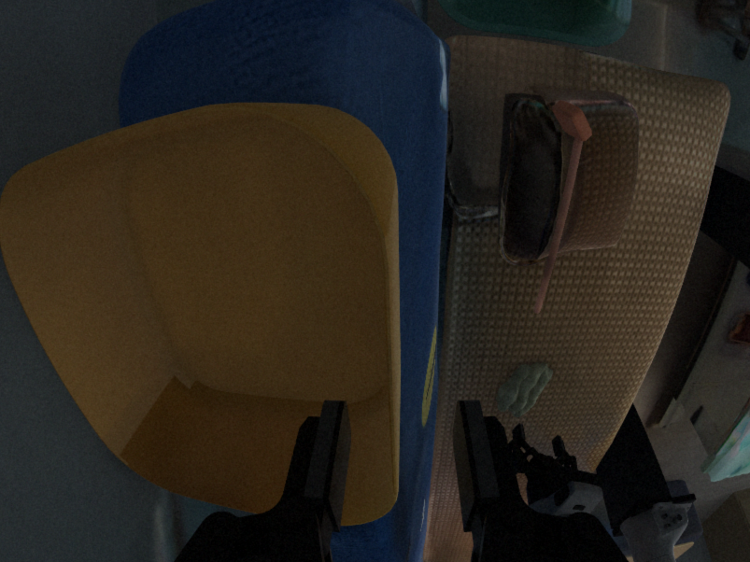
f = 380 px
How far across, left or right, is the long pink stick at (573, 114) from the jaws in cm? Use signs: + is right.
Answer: 17.6
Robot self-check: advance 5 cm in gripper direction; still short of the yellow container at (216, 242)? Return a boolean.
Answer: true
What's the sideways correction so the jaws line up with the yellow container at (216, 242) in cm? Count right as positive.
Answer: -10.0
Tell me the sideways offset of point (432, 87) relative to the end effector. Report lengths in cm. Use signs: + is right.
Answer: 2.7
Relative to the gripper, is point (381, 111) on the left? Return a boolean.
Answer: true
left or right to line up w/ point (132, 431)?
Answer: left
